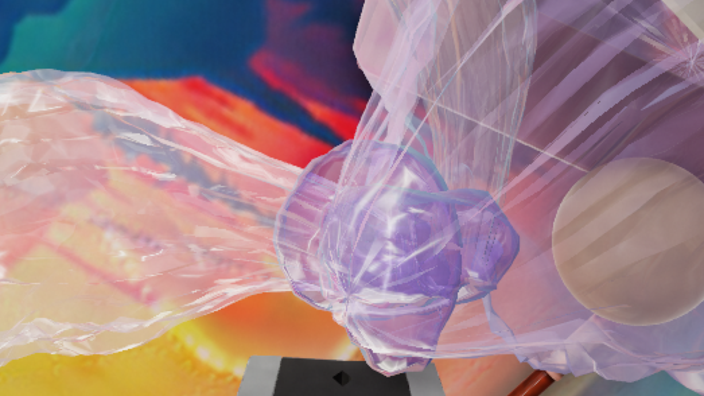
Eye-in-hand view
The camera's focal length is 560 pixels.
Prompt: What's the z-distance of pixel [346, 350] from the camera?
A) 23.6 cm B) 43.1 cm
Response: A

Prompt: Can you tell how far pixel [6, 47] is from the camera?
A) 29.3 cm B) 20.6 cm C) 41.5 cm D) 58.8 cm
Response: B

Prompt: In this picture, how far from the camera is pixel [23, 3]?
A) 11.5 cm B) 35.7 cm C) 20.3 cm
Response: C

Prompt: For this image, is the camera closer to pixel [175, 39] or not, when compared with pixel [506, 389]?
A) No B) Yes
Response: B

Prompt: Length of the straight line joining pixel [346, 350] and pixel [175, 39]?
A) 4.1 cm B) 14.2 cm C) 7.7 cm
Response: B

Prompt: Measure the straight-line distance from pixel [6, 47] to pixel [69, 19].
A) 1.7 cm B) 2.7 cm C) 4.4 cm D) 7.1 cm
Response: B

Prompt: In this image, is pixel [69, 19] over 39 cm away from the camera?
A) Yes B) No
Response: B

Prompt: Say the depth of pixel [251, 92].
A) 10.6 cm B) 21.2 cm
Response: B

